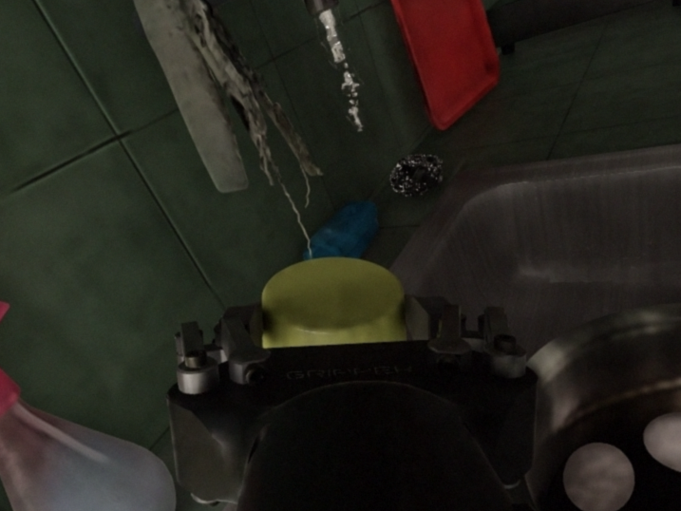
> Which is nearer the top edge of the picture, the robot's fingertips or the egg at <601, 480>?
the robot's fingertips
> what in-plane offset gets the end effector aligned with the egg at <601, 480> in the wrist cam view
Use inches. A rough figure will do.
7 inches right; 6 inches down
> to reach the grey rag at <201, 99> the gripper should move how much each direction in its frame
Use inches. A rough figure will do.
4 inches left; 5 inches up; 5 inches forward
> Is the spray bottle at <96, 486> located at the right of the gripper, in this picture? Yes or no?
no
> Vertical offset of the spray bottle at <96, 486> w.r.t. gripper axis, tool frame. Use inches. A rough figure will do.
4 inches down
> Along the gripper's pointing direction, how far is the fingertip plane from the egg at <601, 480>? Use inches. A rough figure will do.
2 inches
